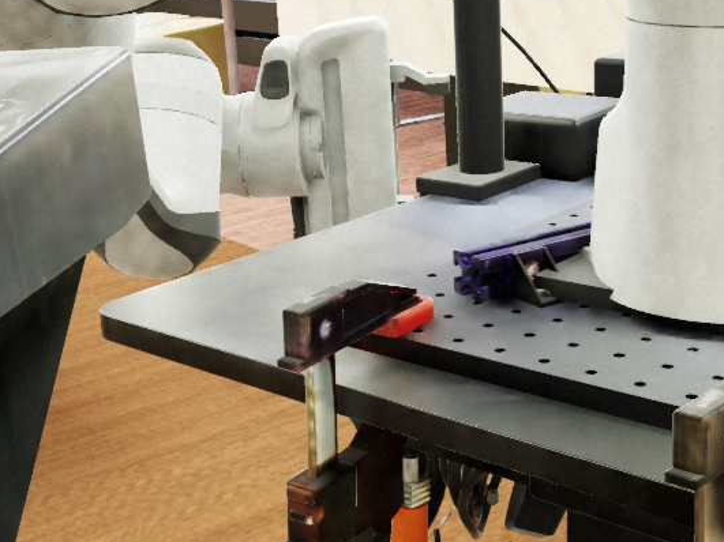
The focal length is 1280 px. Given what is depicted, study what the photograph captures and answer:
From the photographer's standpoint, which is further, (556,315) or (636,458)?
(556,315)

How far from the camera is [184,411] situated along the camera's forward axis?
2.66m

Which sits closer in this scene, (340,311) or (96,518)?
(340,311)

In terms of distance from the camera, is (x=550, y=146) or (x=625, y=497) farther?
(x=550, y=146)

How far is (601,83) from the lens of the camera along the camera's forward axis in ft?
3.51

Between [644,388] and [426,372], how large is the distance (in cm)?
11.4

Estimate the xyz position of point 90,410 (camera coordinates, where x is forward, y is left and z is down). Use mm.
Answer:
(2700, 566, 292)

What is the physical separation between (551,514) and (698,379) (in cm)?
17.4

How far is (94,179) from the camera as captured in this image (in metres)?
0.38

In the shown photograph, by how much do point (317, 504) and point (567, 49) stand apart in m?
2.38

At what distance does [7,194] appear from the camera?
0.29 meters

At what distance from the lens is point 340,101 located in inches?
40.75

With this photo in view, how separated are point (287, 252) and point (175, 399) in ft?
6.38

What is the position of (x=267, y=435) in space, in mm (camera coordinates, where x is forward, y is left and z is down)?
(2526, 184, 322)

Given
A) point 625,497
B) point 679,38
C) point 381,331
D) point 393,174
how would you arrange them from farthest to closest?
point 393,174
point 381,331
point 679,38
point 625,497

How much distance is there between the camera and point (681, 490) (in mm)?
498

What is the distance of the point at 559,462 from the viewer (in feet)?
1.76

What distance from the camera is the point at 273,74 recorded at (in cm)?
101.8

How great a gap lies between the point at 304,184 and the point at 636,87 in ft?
1.53

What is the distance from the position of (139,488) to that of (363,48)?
1498mm

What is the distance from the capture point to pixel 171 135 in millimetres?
943

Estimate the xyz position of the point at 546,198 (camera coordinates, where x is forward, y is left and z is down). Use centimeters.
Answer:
(93.9, -13.6, -5.4)

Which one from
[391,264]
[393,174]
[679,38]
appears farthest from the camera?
[393,174]
